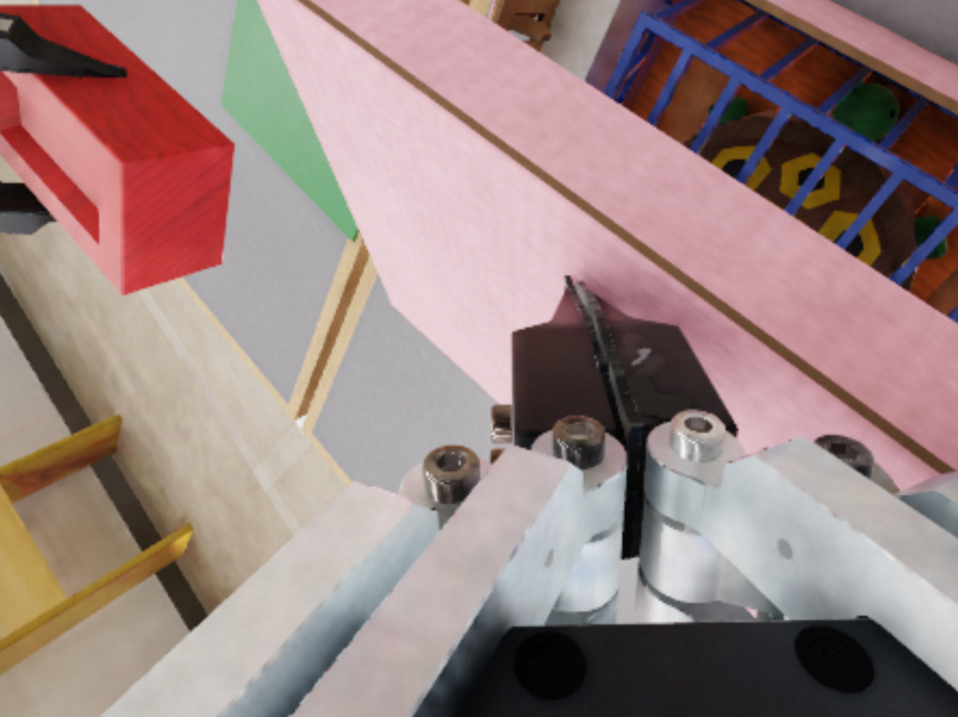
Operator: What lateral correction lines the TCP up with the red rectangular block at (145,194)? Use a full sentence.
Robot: Measured left/right from the fingertips, the red rectangular block sits 139 mm to the left.
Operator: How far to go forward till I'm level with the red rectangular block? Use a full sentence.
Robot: The gripper's remaining advance to be level with the red rectangular block is 97 mm.
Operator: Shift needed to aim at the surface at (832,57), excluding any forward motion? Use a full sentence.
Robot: Centering the claw on the surface at (832,57) means moving it 105 mm to the right and 40 mm up.
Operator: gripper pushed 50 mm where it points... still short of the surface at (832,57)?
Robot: yes
